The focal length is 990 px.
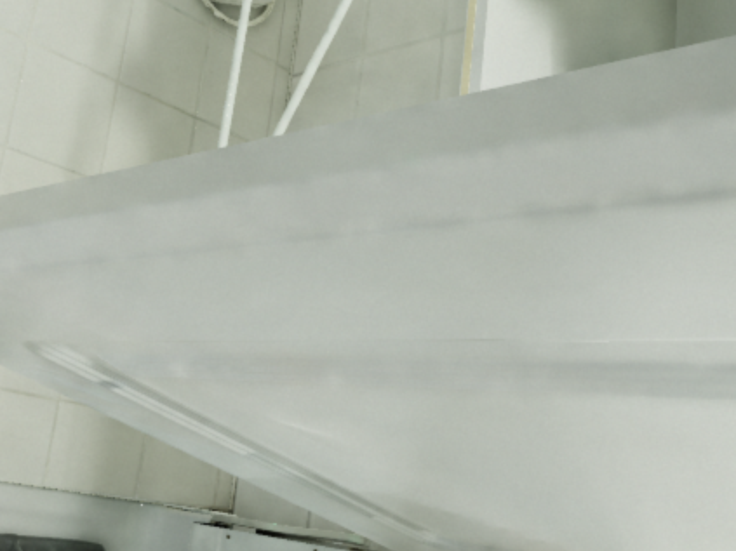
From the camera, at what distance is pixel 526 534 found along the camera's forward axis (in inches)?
15.91

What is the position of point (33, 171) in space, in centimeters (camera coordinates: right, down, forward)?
(-32.4, -10.1, 91.3)

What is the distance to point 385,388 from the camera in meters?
0.264

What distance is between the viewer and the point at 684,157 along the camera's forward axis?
5.38 inches

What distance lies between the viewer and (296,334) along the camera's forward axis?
240 mm

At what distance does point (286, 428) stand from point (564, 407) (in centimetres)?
12.7

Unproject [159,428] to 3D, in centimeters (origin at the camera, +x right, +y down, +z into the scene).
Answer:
(-8.8, 6.4, 40.8)

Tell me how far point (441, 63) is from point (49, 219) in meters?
0.875

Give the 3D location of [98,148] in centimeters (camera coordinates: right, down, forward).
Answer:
(-27.7, -13.0, 97.4)

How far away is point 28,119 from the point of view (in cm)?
91.1

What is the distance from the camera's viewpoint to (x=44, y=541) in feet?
2.997

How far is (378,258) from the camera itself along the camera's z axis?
0.184 meters

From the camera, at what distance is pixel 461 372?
0.797 ft

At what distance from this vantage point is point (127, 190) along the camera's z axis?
8.21 inches
